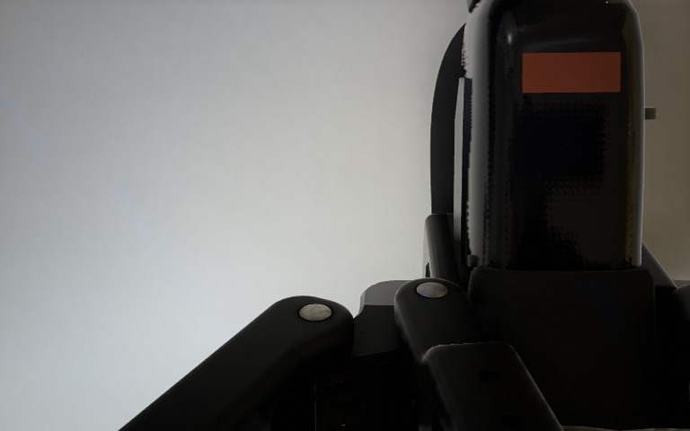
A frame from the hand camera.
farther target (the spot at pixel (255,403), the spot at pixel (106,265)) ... the spot at pixel (106,265)
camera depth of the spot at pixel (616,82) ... 4.8 in
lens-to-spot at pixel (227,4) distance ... 8.7 in
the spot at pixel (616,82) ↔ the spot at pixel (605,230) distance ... 0.9 in
